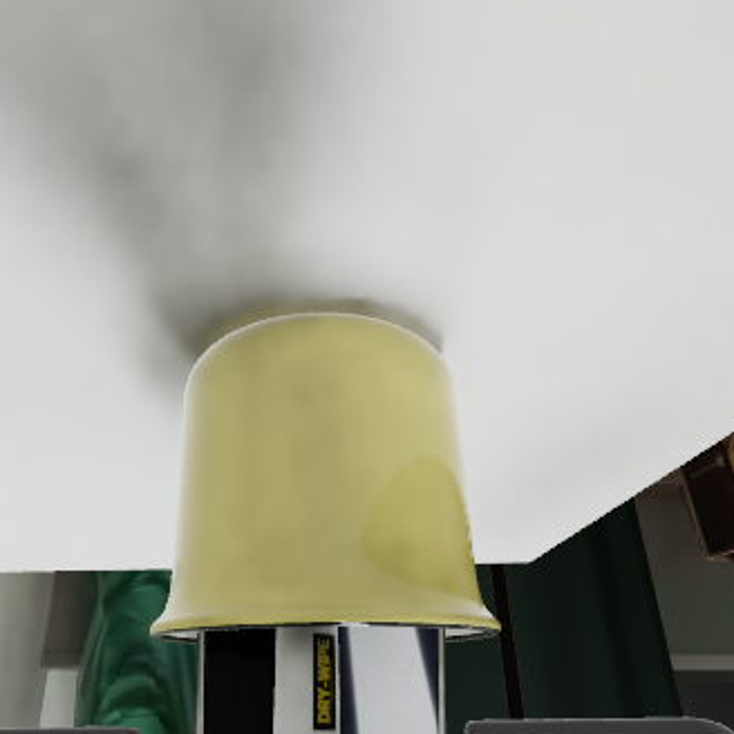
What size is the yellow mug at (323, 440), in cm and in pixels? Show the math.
Physical size ≈ 8.1 cm
Opposite edges: (322, 313), (325, 626)
Apparent size = √((325 − 322)² + (626 − 313)²) = 313 px
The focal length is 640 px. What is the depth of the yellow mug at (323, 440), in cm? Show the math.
Distance from the camera = focal length × physical size / apparent size = 640 × 8.1 / 313 = 16.6 cm
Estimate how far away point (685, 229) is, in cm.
15.6
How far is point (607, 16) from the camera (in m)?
0.10
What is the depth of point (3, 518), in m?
0.43
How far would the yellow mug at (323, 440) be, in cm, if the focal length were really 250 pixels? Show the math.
Distance from the camera = focal length × physical size / apparent size = 250 × 8.1 / 313 = 6.5 cm
